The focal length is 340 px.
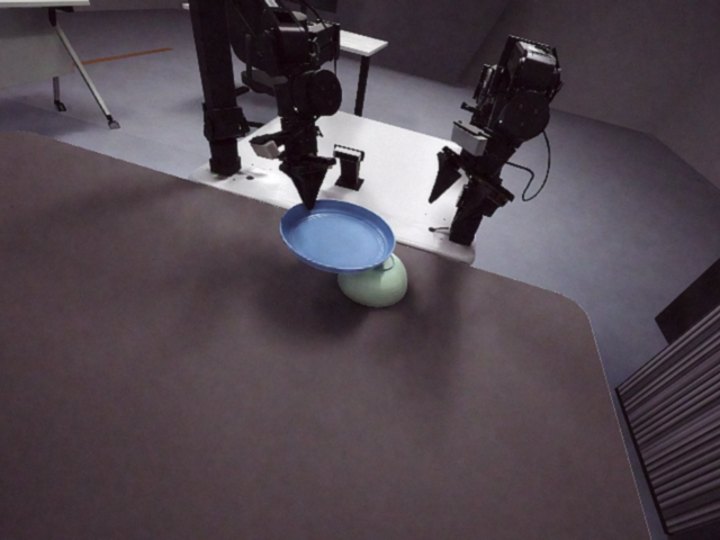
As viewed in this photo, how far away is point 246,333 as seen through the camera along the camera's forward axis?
1.749ft

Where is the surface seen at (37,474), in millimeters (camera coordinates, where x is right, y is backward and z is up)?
(-328, -371, -208)

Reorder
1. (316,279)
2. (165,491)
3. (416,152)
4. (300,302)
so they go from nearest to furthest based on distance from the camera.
(165,491), (300,302), (316,279), (416,152)

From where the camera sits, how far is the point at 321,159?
0.55 m

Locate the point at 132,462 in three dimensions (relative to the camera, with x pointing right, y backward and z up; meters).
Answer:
(-0.246, -0.388, -0.209)

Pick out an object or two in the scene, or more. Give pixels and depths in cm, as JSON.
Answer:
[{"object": "blue plate", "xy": [314, 241], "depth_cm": 59.1}]

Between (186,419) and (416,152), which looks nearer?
(186,419)

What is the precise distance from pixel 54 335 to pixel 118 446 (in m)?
0.20

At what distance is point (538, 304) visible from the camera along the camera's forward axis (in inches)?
26.90

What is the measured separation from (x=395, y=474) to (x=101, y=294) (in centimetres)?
50.4

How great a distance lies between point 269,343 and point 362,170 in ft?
2.09

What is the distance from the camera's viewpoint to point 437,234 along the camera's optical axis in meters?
0.81

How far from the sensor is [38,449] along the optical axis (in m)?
0.39

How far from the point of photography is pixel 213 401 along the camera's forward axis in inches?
17.71

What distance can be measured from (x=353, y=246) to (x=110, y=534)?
0.45 meters

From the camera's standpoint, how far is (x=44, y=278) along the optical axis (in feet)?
1.83

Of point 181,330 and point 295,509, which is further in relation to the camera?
point 181,330

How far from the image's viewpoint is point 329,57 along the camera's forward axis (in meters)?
1.28
